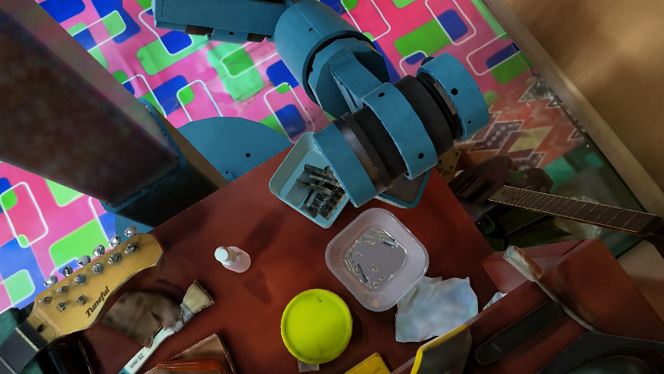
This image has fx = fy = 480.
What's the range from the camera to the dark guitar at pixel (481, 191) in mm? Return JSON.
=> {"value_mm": 1312}
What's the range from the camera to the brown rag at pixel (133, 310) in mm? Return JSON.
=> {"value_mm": 676}
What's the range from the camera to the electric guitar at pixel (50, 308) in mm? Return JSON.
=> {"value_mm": 625}
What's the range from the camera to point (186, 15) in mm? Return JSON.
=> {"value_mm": 455}
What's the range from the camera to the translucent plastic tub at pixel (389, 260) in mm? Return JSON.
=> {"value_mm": 691}
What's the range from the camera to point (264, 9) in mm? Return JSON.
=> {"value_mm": 476}
